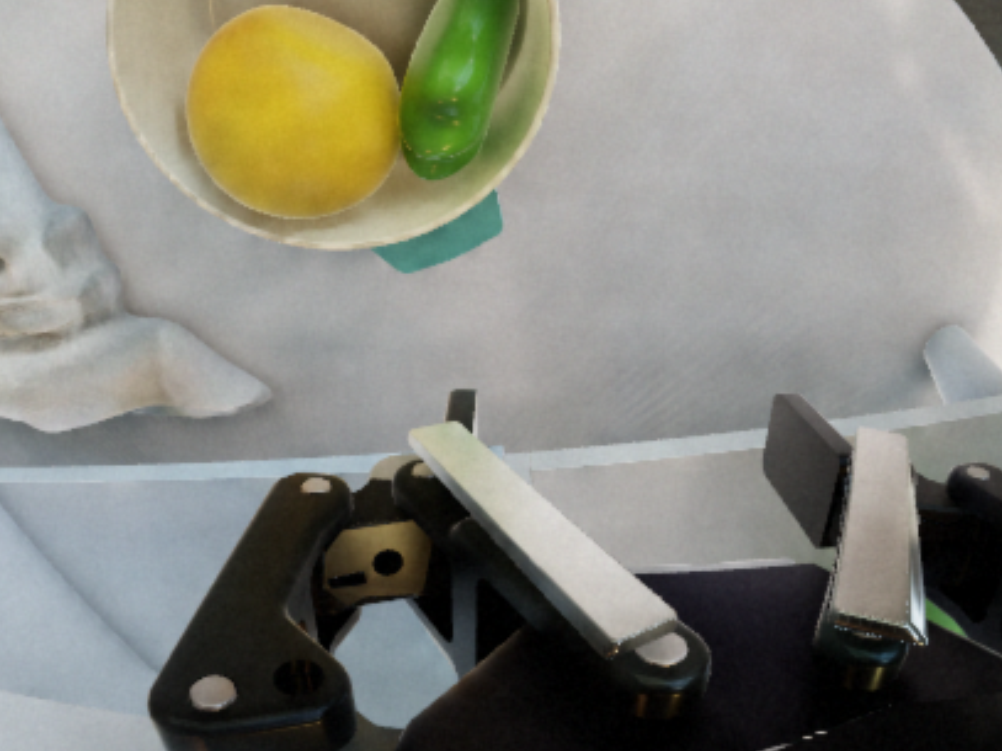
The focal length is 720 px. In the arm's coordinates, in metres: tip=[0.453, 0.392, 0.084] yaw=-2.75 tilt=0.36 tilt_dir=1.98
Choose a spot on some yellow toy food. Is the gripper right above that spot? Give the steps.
Yellow toy food: at (318, 107)
Where the gripper would land: (577, 193)
Gap right in the image ≈ -0.079 m
Gap up in the image ≈ 0.058 m
Image right, in the arm's axes = (cos(yaw), sin(yaw)) = (cos(-2.75), sin(-2.75)) = (-0.924, -0.382)
Image up, in the arm's axes = (-sin(yaw), cos(yaw)) = (0.382, -0.924)
Move = gap right × image right + gap up × image up = -0.079 × (-0.924, -0.382) + 0.058 × (0.382, -0.924) = (0.095, -0.023) m
Target = tip + move = (0.453, 0.392) + (0.095, -0.023) = (0.548, 0.369) m
Distance to move = √(0.095² + (-0.023)²) = 0.098 m
Lined up (within 0.02 m)? 0.098 ≥ 0.02, so no
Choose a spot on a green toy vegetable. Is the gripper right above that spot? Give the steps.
Green toy vegetable: at (481, 20)
Where the gripper would land: (577, 193)
Gap right in the image ≈ -0.036 m
Gap up in the image ≈ 0.076 m
Image right, in the arm's axes = (cos(yaw), sin(yaw)) = (cos(-2.75), sin(-2.75)) = (-0.924, -0.382)
Image up, in the arm's axes = (-sin(yaw), cos(yaw)) = (0.382, -0.924)
Move = gap right × image right + gap up × image up = -0.036 × (-0.924, -0.382) + 0.076 × (0.382, -0.924) = (0.062, -0.056) m
Target = tip + move = (0.453, 0.392) + (0.062, -0.056) = (0.515, 0.336) m
Distance to move = √(0.062² + (-0.056)²) = 0.084 m
Lined up (within 0.02 m)? 0.084 ≥ 0.02, so no
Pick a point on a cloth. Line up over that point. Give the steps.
Cloth: at (33, 343)
Where the gripper would land: (577, 193)
Gap right in the image ≈ -0.226 m
Gap up in the image ≈ -0.042 m
Image right, in the arm's axes = (cos(yaw), sin(yaw)) = (cos(-2.75), sin(-2.75)) = (-0.924, -0.382)
Image up, in the arm's axes = (-sin(yaw), cos(yaw)) = (0.382, -0.924)
Move = gap right × image right + gap up × image up = -0.226 × (-0.924, -0.382) + (-0.042) × (0.382, -0.924) = (0.193, 0.125) m
Target = tip + move = (0.453, 0.392) + (0.193, 0.125) = (0.646, 0.517) m
Distance to move = √(0.193² + 0.125²) = 0.230 m
Lined up before moving (within 0.02 m)? 0.230 ≥ 0.02, so no
